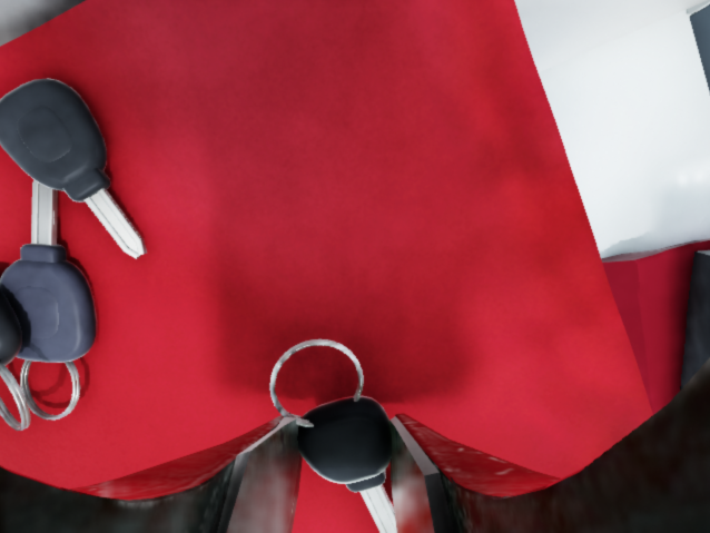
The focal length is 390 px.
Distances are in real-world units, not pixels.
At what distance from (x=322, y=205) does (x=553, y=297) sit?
7.6 centimetres

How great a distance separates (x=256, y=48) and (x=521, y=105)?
0.08 metres

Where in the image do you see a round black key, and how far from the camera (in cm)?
(72, 161), 11.4 cm

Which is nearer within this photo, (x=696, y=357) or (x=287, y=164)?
(x=287, y=164)

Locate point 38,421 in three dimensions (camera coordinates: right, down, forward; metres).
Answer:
(-0.111, 0.054, 0.136)

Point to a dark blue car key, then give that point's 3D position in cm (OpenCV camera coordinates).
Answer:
(53, 327), at (-9.5, 1.9, 12.2)

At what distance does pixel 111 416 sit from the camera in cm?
13.4

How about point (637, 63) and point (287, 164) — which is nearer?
point (287, 164)

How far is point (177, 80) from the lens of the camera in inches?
4.56

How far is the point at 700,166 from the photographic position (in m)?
0.66

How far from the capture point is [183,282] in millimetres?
125

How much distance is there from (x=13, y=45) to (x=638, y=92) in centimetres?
81.7

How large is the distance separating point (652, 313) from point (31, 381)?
2.536ft

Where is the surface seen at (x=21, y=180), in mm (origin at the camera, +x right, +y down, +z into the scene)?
(-106, -27, 123)

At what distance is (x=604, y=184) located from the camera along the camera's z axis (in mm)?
675

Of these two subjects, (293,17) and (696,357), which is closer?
(293,17)

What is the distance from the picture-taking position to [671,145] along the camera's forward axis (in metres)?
0.66

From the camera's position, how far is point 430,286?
0.398ft

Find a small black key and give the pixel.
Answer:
(362, 425)

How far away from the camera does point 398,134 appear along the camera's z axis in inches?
4.52
